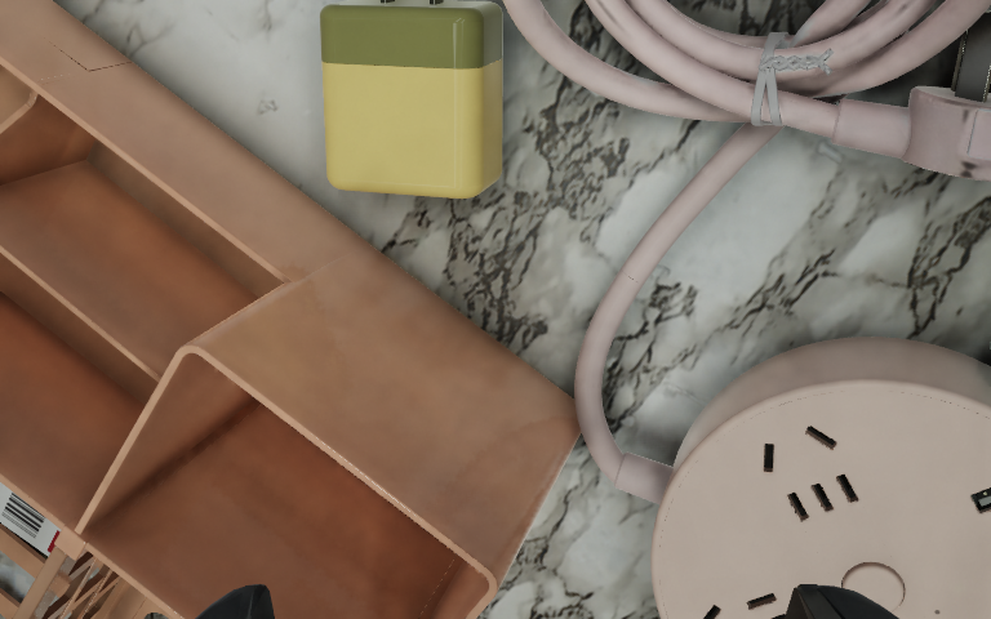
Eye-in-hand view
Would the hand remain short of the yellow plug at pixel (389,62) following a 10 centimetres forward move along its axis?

yes

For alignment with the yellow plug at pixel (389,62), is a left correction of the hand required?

yes

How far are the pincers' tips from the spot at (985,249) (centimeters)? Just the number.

19.8

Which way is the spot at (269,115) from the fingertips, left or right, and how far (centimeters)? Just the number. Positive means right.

-6.7

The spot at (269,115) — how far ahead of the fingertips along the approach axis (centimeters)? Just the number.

19.8

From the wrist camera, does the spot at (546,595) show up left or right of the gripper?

right

